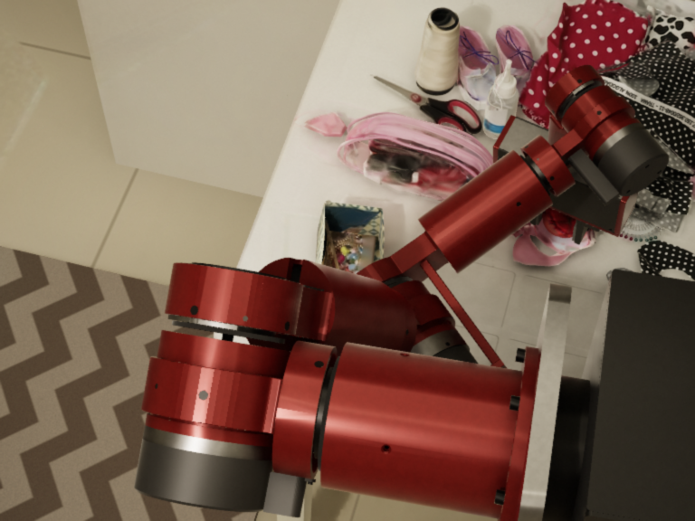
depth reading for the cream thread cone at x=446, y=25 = 167 cm
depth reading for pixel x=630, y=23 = 178 cm
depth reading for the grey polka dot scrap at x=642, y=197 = 163 cm
